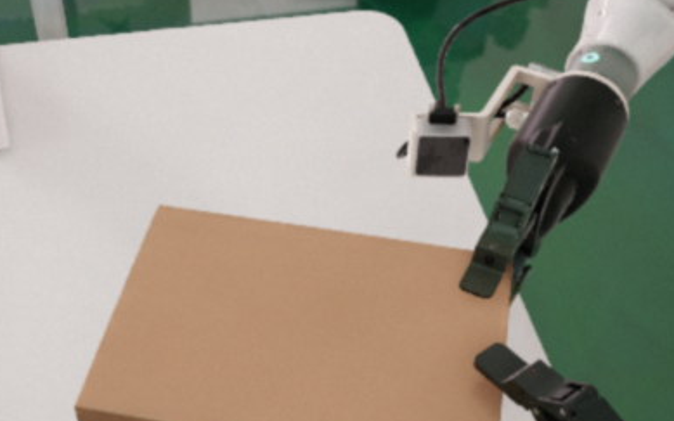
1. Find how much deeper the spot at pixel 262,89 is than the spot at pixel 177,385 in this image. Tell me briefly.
The spot at pixel 262,89 is farther by 61.6 cm.
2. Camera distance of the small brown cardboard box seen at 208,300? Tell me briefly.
I'd say 67.7 cm.
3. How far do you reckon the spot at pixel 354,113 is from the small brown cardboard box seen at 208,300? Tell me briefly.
approx 57.3 cm
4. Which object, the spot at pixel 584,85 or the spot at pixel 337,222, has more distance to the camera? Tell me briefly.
Farther: the spot at pixel 337,222
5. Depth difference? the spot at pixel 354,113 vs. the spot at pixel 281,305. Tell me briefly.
The spot at pixel 354,113 is 54.2 cm farther back.
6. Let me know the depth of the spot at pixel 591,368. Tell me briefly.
It's about 184.6 cm away.
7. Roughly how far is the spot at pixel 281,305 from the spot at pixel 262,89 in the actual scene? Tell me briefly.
Close to 60.5 cm.
